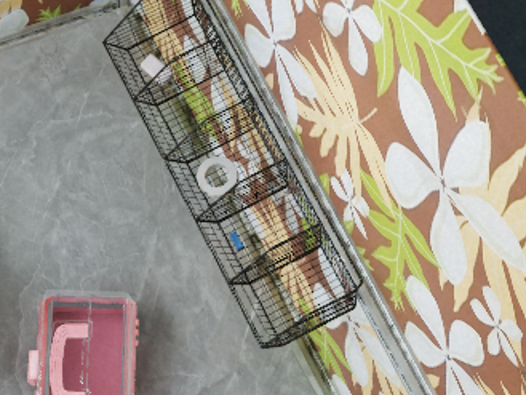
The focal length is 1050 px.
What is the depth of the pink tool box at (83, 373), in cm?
164.4
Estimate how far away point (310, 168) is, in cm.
152.6
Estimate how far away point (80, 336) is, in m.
1.663
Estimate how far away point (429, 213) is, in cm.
124.5
